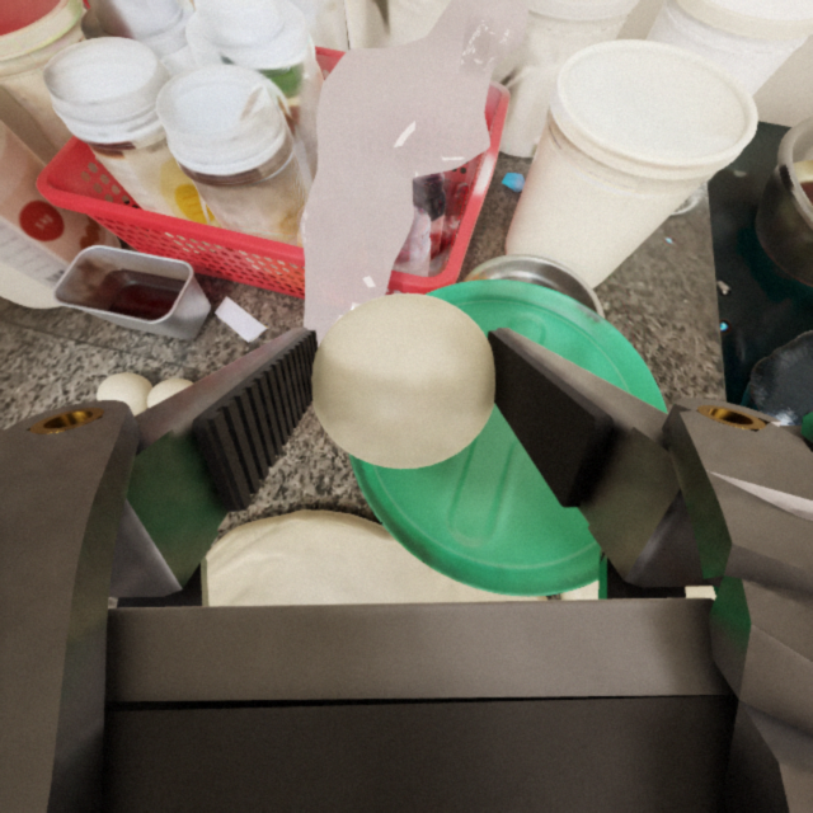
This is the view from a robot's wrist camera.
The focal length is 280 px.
the plastic bag at (x=399, y=136) position wrt fingertips (mm; use signs: + is right and down and forward): [+0, -128, +231]
the tub at (x=656, y=130) position wrt fingertips (mm; use signs: + is right and down and forward): [+226, -131, +223]
nearer jaws the metal tray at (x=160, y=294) vs the white paper label: white paper label
